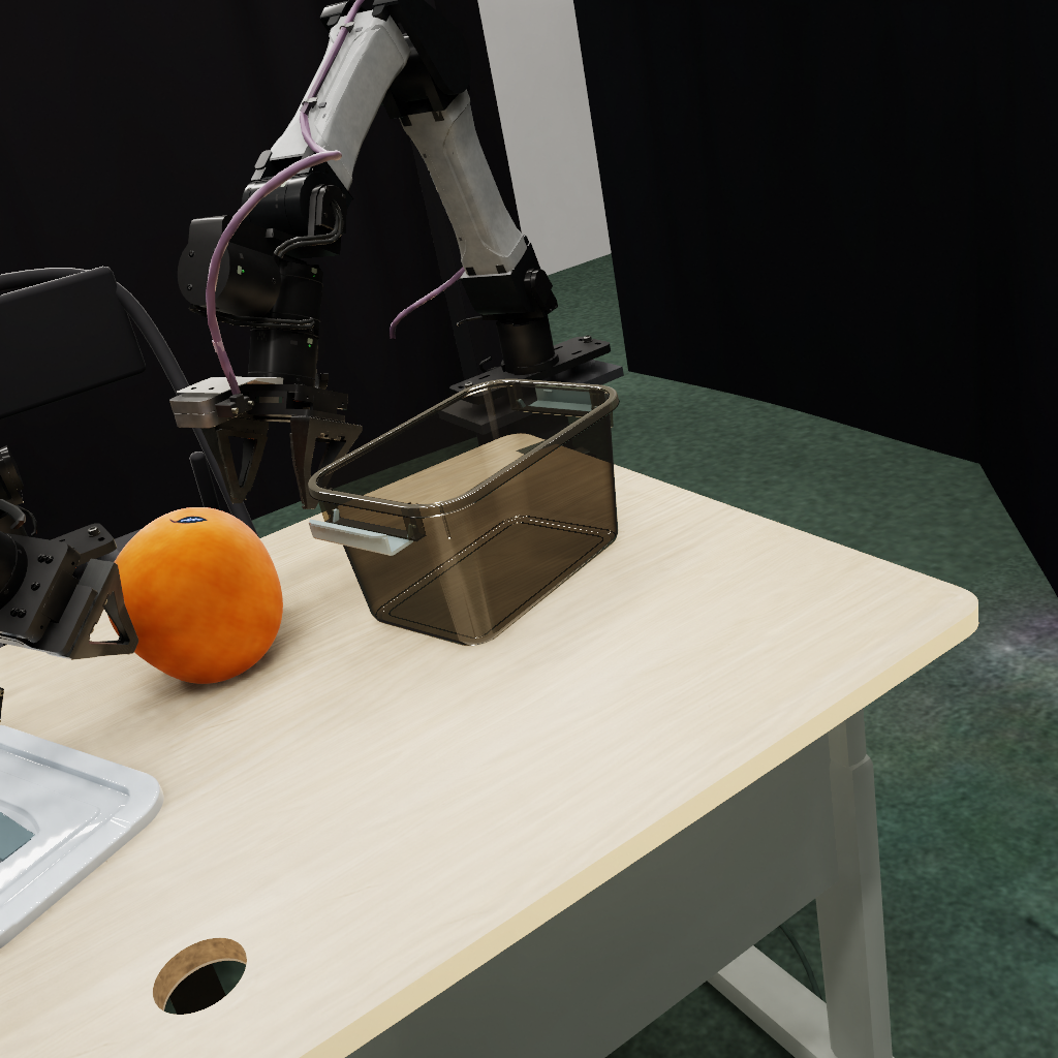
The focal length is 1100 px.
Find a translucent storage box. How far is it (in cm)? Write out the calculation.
Pixel: (499, 530)
Edge pixels: (358, 581), (611, 440)
Size in the image = sqrt((611 - 358)^2 + (581 - 440)^2) = 290 px
Actual size ≈ 23.1 cm
Depth = focal length * actual size / size in the image = 1100 * 23.1 / 290 = 87.6 cm
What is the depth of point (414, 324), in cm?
276.4
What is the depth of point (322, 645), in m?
0.871
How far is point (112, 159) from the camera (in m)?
2.305
